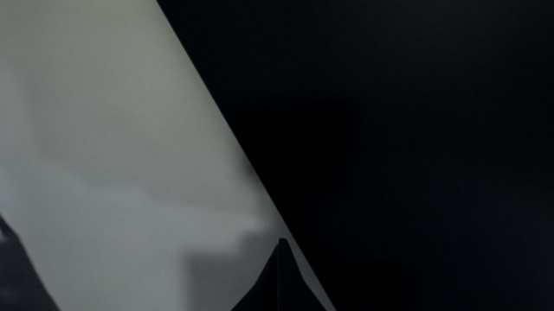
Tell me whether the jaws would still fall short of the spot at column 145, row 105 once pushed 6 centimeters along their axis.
No.
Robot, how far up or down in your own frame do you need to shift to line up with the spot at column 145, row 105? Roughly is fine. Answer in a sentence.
Jog 6 centimeters up.
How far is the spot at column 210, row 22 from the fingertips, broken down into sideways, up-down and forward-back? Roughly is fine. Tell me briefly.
Estimate: 3 centimeters left, 9 centimeters up and 1 centimeter forward.
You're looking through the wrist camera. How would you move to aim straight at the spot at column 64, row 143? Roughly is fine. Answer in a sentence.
Adjust 11 centimeters left and 4 centimeters up.
